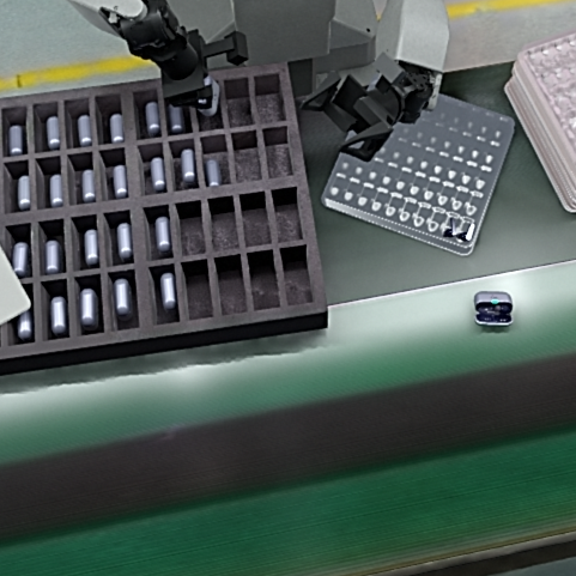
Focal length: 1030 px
The distance of the spot at <331, 539> from the stacked trays located at <574, 164> is about 0.7 m.
Out of the spot at <242, 155> and the spot at <101, 46>, the one further from the camera is the spot at <101, 46>.
The distance from the camera to the stacked trays located at <574, 164> is 1.6 m.
Seen from the camera, of the spot at <331, 539> and the spot at <309, 7> the further one is the spot at <309, 7>.
The distance between the lens and the spot at <431, 374> is 1.6 m.
The depth at the spot at <67, 349> is 1.5 m.
